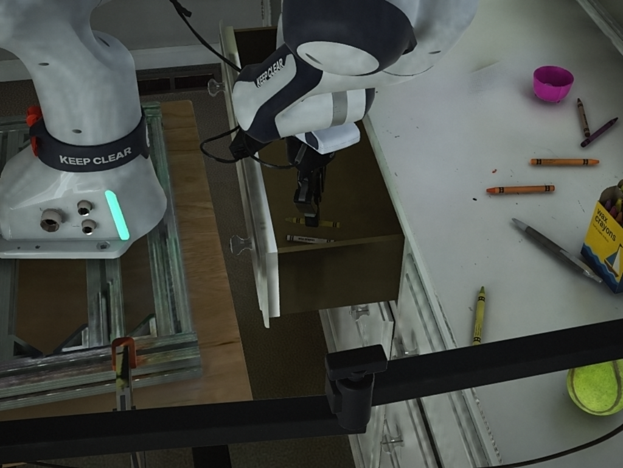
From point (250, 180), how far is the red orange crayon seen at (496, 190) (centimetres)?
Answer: 37.9 centimetres or so.
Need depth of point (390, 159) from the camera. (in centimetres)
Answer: Maybe 112.8 centimetres.
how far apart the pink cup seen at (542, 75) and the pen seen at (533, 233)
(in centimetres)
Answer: Just about 34.5 centimetres.
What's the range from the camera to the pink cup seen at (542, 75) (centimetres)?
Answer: Depth: 124.6 centimetres.
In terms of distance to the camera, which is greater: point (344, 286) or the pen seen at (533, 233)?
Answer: Point (344, 286) is deeper.
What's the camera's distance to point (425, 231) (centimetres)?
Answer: Point (425, 231) sits about 102.4 centimetres away.
